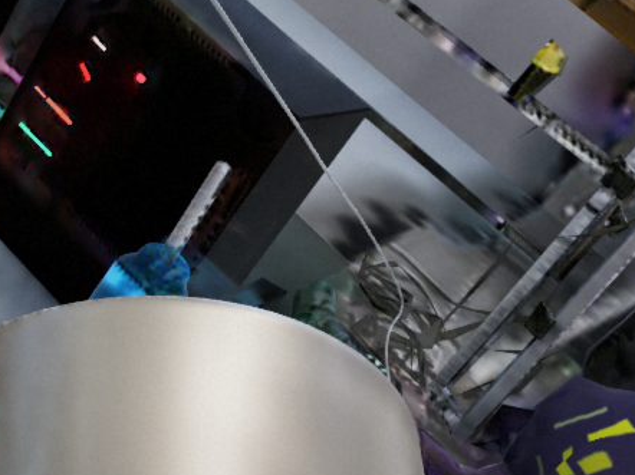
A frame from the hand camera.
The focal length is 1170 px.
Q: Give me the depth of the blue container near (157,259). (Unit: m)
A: approx. 1.597 meters
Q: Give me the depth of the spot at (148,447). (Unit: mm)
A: approx. 150 millimeters
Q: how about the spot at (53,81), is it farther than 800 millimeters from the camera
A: yes
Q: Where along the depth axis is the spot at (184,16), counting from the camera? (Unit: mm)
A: approx. 1643 millimeters
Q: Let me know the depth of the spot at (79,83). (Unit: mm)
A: approx. 1743 millimeters
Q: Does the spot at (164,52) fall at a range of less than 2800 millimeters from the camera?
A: yes
